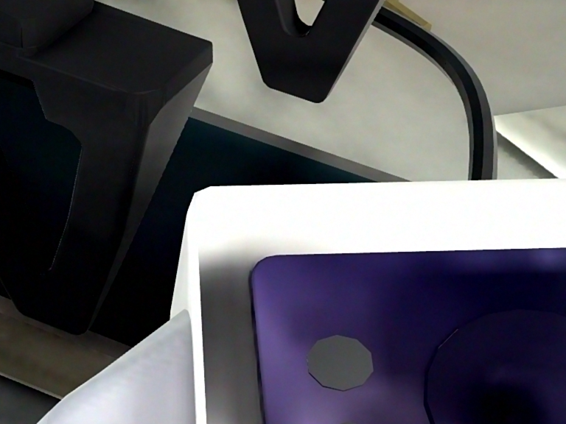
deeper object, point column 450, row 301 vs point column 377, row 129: point column 377, row 129
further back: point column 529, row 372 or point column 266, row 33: point column 266, row 33
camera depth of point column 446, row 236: 9.9 inches
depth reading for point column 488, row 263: 9.8 inches
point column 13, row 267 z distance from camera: 16.1 inches
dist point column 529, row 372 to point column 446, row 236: 0.8 inches
